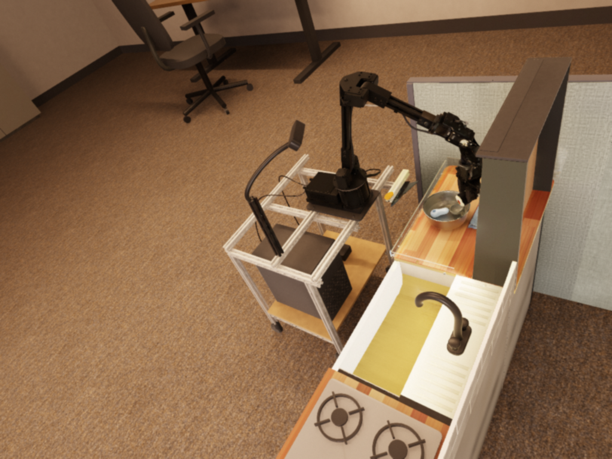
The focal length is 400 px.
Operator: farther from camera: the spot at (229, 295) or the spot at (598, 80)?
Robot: the spot at (229, 295)
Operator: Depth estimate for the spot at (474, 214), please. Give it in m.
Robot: 1.06 m
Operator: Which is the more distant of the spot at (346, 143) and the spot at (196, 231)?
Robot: the spot at (196, 231)
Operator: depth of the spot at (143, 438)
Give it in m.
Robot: 1.47 m
